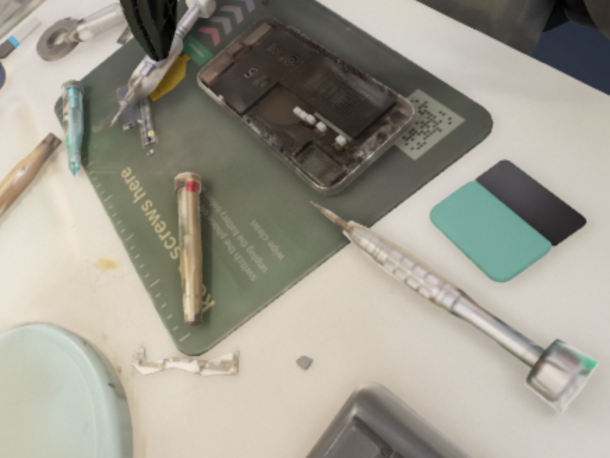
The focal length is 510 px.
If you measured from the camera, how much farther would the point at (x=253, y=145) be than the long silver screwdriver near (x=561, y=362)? 3.9 inches
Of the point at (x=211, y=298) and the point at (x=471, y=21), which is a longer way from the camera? the point at (x=471, y=21)
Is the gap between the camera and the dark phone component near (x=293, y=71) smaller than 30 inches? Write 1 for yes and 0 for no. 1
